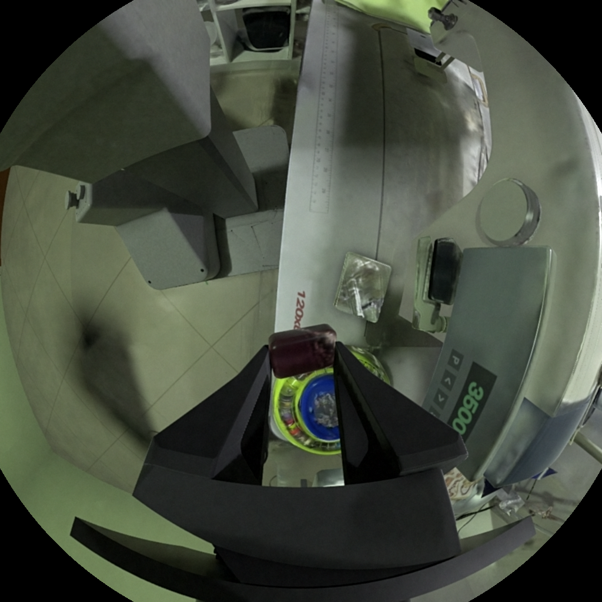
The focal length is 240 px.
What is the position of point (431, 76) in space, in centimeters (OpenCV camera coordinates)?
(19.8, -34.1, 20.3)

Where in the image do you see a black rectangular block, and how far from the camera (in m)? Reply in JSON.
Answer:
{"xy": [441, 278], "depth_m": 0.145}

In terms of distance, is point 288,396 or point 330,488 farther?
point 288,396

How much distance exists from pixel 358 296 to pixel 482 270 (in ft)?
0.466

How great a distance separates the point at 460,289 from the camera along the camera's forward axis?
14.6cm

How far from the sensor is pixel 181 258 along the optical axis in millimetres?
572

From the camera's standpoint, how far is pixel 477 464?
93 millimetres

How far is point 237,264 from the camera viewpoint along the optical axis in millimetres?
733

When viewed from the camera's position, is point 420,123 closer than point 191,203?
Yes

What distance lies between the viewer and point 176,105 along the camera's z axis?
0.361 ft

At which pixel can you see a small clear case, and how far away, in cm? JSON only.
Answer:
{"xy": [358, 276], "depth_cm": 24.9}

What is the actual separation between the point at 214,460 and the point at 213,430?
10 mm

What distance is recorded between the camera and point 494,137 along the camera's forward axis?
0.105m

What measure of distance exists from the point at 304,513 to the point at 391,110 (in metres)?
0.359

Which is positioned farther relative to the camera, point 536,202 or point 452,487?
point 452,487

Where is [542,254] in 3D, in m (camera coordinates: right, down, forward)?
(0.126, -0.024, 0.075)

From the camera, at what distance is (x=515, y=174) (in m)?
0.095

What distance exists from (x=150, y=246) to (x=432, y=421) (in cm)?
66.7

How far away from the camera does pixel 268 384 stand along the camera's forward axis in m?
0.106
